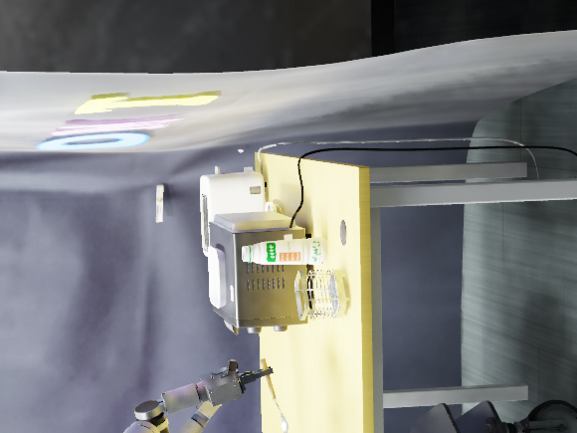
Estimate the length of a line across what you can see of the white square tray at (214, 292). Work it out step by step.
Real size ≈ 15.4 cm
Opposite edges: (216, 247), (218, 308)
Size in pixels = √((218 − 216)² + (308 − 247)²) = 61 px
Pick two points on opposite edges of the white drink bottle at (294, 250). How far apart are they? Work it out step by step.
Real size ≈ 20.1 cm
Opposite edges: (241, 250), (328, 250)
Size in pixels = 328 − 241 = 87 px
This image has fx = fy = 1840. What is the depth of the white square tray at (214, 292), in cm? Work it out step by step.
Depth = focal length × real size ÷ size in pixels = 1840 × 15.4 ÷ 61 = 464.5 cm
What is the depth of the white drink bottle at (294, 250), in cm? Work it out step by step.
Depth = focal length × real size ÷ size in pixels = 1840 × 20.1 ÷ 87 = 425.1 cm
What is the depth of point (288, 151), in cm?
547.7
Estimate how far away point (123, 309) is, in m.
5.610
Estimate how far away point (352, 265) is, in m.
4.053
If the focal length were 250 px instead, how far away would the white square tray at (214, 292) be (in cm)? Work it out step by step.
Depth = focal length × real size ÷ size in pixels = 250 × 15.4 ÷ 61 = 63.1 cm
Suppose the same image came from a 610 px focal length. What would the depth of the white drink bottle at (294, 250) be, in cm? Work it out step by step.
Depth = focal length × real size ÷ size in pixels = 610 × 20.1 ÷ 87 = 140.9 cm
